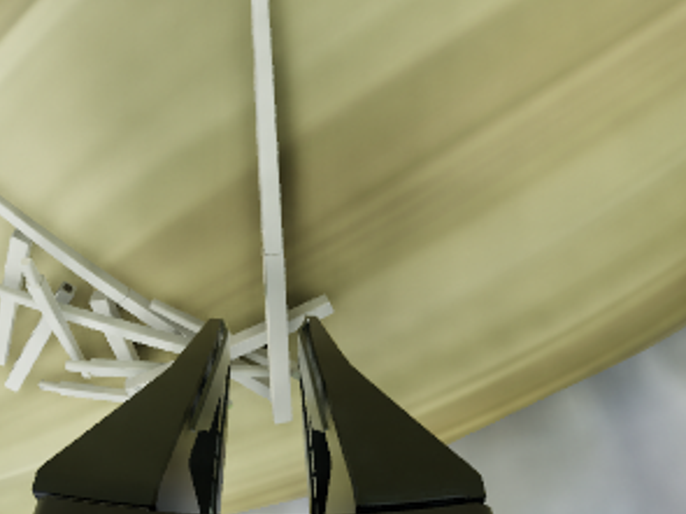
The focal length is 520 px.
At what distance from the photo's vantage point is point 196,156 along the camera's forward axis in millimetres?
148

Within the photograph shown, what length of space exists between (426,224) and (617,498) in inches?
6.50

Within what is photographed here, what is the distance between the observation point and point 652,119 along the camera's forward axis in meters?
0.156

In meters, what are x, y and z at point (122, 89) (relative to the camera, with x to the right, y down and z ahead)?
(-0.062, -0.047, 0.131)

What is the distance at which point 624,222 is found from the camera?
185 millimetres

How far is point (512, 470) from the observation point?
0.243 meters

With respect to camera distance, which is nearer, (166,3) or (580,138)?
(166,3)

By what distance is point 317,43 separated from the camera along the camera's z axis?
130 mm

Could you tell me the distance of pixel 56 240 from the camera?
0.525 feet

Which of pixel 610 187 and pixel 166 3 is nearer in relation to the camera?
pixel 166 3

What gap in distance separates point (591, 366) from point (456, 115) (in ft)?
0.559

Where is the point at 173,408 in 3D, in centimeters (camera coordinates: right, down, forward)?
(-3.1, 2.9, 9.1)

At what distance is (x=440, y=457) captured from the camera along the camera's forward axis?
0.263ft

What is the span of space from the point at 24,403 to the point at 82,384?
0.168 ft

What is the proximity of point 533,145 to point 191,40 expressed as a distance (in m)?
0.110

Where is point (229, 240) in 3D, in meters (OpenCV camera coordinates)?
(-0.038, -0.005, 0.170)

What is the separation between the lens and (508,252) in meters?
0.187

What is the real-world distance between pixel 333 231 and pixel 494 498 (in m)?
0.170

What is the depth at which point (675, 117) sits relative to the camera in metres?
0.156

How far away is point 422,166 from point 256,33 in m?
0.066
